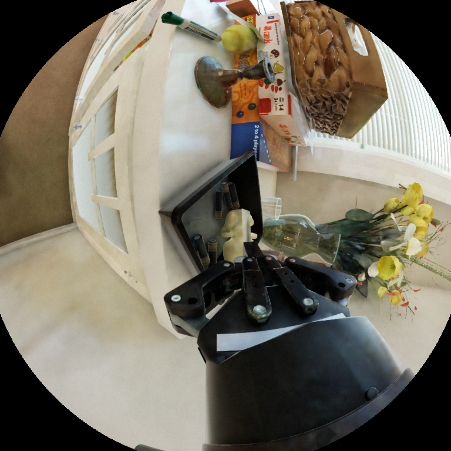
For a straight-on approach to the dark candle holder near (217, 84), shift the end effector 3.3 centimeters left and 21.5 centimeters up.
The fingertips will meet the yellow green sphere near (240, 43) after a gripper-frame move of 0.2 centimeters right, 31.1 centimeters up and 6.9 centimeters forward.
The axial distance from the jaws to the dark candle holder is 6.7 centimeters.
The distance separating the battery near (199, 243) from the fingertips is 7.3 centimeters.
